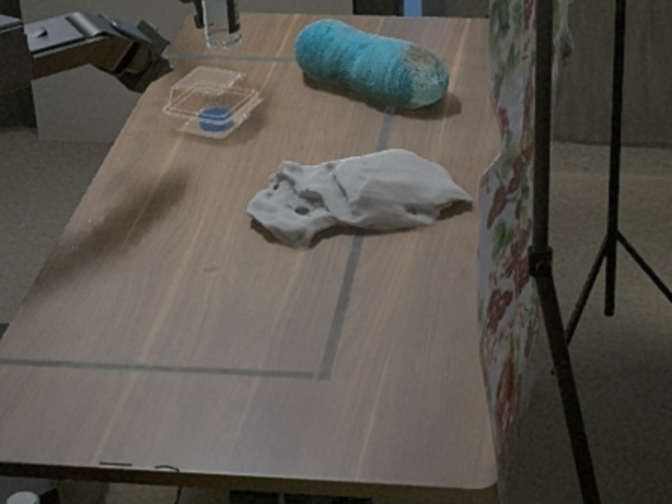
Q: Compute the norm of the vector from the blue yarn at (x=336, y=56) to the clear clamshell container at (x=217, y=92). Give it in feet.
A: They're about 0.8 ft apart.
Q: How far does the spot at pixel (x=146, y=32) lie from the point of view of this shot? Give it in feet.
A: 9.4 ft from the camera.
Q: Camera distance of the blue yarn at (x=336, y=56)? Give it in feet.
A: The blue yarn at (x=336, y=56) sits about 10.5 ft away.
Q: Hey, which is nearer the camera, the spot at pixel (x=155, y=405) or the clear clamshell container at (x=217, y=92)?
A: It's the spot at pixel (x=155, y=405).
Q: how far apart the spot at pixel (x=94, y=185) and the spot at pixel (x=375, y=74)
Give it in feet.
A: It comes to 1.8 ft.
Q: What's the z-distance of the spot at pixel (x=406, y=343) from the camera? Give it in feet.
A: Estimated at 8.3 ft.
